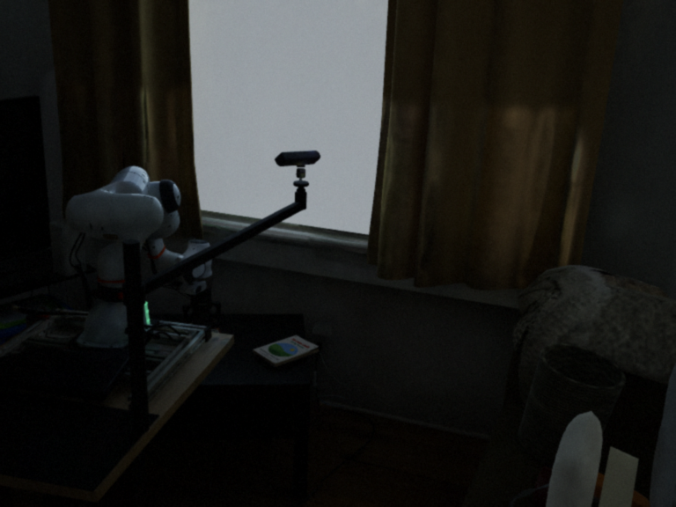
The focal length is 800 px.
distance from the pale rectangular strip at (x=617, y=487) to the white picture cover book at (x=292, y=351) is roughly 4.1 feet
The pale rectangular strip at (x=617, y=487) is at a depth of 6.0 feet.
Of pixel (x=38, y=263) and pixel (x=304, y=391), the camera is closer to pixel (x=304, y=391).
